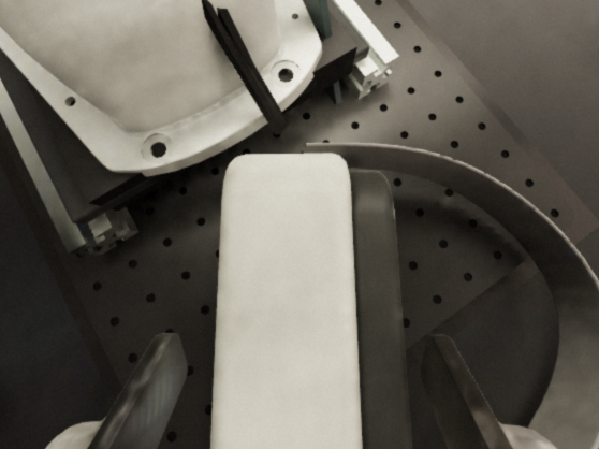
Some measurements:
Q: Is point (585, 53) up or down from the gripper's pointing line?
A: up
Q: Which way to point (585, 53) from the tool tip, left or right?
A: right
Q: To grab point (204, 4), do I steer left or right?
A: left
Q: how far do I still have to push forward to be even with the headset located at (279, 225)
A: 1.6 cm
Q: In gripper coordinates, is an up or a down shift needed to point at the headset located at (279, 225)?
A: up
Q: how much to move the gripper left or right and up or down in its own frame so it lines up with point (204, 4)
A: left: 3.8 cm / up: 11.4 cm
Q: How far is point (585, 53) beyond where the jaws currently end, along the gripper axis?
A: 17.7 cm
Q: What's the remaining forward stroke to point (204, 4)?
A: 4.8 cm
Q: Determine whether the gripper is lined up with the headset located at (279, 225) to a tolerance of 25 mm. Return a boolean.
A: false
